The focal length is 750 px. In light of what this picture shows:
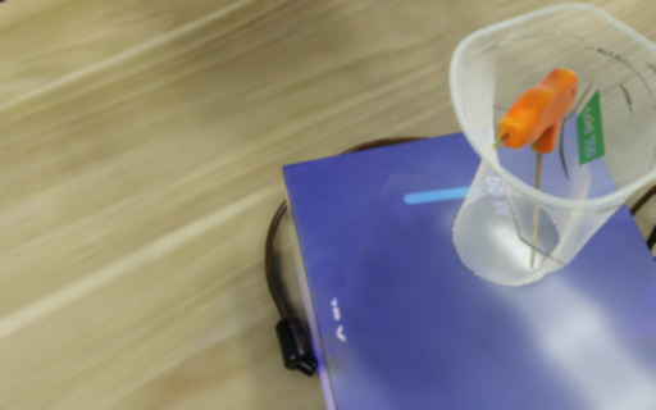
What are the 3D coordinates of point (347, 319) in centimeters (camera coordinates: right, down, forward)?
(0.9, 5.5, 35.9)

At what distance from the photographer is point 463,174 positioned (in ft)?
1.32

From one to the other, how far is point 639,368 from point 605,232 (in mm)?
72

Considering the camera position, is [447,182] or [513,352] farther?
[447,182]

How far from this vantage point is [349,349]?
1.150 ft

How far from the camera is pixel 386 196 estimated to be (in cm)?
39.6

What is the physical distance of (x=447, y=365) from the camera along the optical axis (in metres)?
0.34

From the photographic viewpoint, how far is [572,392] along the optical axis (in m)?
0.34

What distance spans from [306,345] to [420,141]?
0.429 feet

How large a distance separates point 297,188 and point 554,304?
142 millimetres

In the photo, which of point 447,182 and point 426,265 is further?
point 447,182

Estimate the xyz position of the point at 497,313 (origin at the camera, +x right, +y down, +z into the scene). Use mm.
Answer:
(81, 52, 359)

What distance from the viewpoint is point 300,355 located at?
1.373 ft

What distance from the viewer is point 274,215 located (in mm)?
485

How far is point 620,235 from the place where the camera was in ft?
1.25

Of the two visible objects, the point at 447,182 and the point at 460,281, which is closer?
the point at 460,281

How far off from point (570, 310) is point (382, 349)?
9.2 centimetres
